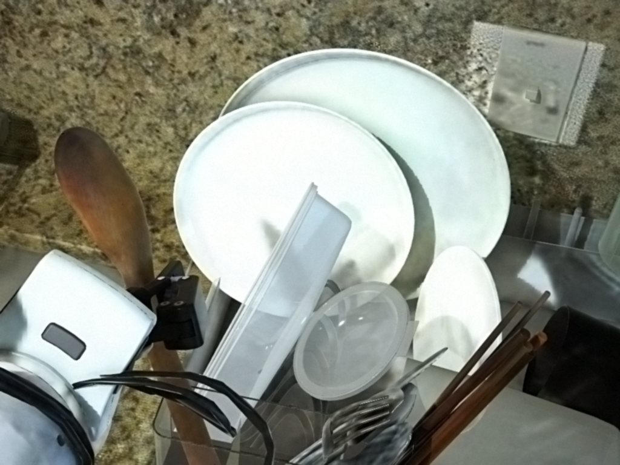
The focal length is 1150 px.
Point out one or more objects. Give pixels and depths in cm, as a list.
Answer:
- wooden spoon (110,198): 71.2 cm
- fork (329,440): 74.7 cm
- chopstick (488,341): 74.8 cm
- brown utensil (454,433): 75.7 cm
- small clear bowl (328,349): 83.7 cm
- clear container (303,280): 82.3 cm

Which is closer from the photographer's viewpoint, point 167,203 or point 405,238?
point 405,238

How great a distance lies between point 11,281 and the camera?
1.205 meters

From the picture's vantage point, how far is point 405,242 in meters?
0.975

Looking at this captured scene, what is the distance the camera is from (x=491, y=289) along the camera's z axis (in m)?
0.897

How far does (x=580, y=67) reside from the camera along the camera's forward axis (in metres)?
1.025

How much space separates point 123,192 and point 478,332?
33.0 centimetres

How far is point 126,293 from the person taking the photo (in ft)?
1.857

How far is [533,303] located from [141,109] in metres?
0.439

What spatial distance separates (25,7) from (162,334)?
0.573 metres

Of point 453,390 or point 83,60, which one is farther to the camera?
point 83,60

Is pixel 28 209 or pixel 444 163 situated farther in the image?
pixel 28 209

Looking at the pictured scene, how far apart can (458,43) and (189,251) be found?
306mm

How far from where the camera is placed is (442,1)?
3.328ft

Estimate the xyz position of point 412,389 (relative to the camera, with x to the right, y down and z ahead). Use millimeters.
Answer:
(69, 106, 777)

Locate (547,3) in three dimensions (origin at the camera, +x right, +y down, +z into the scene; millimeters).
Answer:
(205, -198, 992)

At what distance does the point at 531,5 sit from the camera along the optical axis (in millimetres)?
997

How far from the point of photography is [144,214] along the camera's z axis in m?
0.746
